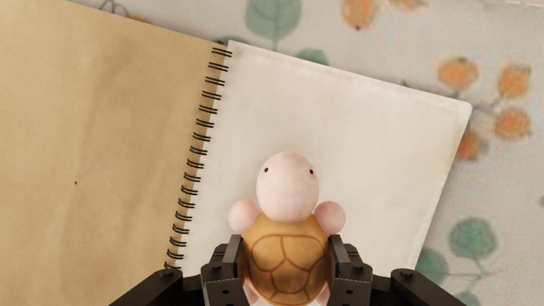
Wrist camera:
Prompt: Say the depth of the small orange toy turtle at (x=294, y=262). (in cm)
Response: 18.4 cm or so.

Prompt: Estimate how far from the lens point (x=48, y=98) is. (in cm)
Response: Point (x=48, y=98) sits about 24.5 cm away.

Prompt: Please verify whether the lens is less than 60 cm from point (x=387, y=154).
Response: Yes

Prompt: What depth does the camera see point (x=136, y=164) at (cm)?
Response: Around 25.5 cm.

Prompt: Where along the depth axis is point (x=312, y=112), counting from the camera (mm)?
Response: That's 246 mm.

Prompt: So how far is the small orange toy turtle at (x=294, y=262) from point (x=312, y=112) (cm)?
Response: I get 9.7 cm.

